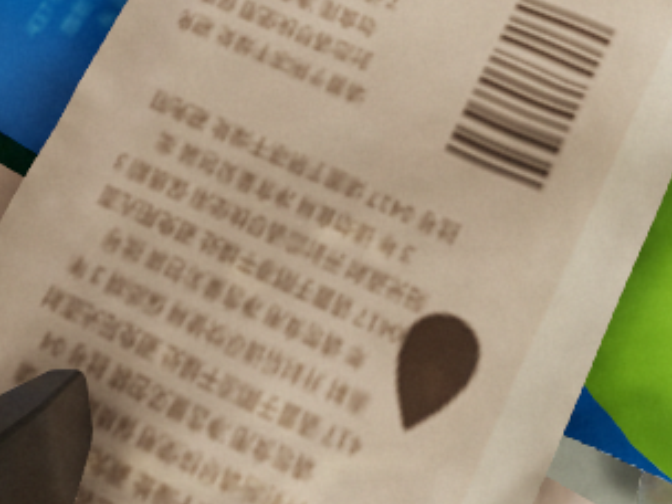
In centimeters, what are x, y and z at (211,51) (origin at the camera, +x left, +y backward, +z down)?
(1.8, -12.3, -2.9)

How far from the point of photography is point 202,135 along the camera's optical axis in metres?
0.121

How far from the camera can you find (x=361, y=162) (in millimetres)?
119

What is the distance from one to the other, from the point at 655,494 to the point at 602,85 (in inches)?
2.47

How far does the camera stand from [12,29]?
0.142 metres

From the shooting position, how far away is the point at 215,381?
11.3cm

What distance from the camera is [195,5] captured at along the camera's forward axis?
0.126 m

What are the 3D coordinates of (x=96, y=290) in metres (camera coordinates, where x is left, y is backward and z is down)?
(0.033, -0.117, 0.005)

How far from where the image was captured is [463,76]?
0.120 meters

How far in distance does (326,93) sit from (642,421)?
64mm

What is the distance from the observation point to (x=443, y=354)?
0.371ft

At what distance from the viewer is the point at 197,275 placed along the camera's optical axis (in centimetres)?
11.7

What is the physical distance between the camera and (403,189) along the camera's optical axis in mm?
118

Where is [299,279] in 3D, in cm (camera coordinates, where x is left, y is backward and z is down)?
(0.5, -11.6, 0.4)

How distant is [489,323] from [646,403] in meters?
0.027
